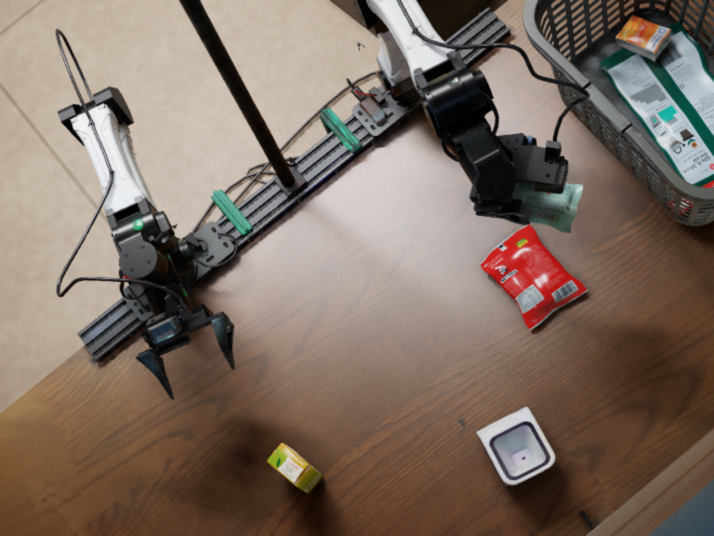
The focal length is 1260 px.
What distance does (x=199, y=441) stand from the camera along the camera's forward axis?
2.06 meters

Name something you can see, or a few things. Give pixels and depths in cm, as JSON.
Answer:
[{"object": "gray plastic basket", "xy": [610, 109], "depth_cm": 182.4}, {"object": "barcode scanner", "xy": [512, 462], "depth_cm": 192.7}, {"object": "red packet", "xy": [541, 274], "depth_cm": 202.6}]

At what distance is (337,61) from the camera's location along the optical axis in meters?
3.06

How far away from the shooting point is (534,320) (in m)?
2.02

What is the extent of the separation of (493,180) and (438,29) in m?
1.36

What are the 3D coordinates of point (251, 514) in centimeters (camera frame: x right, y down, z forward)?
(-16.8, 39.2, 201.5)

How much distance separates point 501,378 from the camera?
2.02 metres

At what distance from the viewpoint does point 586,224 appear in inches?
81.47

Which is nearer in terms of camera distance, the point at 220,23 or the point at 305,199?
the point at 305,199

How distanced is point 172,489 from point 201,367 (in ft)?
0.67

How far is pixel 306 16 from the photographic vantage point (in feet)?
10.20

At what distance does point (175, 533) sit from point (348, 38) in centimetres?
146.0

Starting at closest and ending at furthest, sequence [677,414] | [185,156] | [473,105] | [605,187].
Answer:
[473,105], [677,414], [605,187], [185,156]

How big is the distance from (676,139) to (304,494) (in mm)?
826

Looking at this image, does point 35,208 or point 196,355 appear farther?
point 35,208

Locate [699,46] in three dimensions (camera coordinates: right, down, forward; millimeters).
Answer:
(562, -364, 2074)

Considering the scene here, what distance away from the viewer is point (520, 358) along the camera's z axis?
2.02 meters

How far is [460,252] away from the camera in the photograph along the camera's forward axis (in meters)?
2.09
